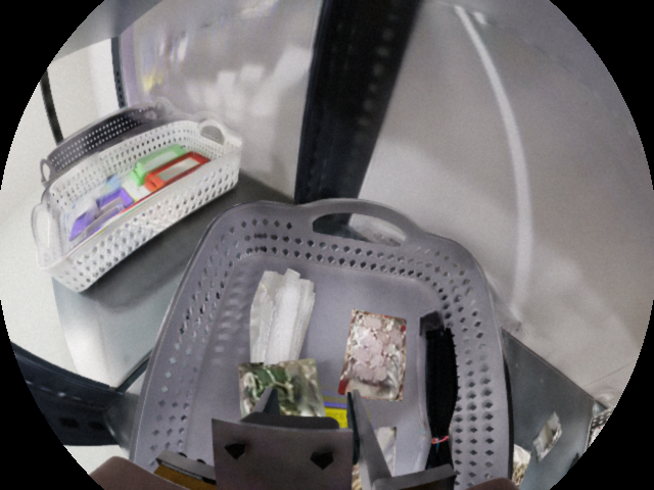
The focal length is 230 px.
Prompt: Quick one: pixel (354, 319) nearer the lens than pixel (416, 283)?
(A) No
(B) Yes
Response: (B)

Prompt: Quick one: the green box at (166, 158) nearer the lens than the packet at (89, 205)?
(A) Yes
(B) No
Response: (B)

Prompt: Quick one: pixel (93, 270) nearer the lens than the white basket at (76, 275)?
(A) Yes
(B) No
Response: (B)

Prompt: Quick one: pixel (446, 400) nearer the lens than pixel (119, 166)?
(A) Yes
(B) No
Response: (A)

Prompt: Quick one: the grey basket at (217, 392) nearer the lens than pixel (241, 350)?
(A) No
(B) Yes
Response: (B)

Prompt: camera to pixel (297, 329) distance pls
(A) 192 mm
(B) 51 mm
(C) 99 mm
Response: (A)

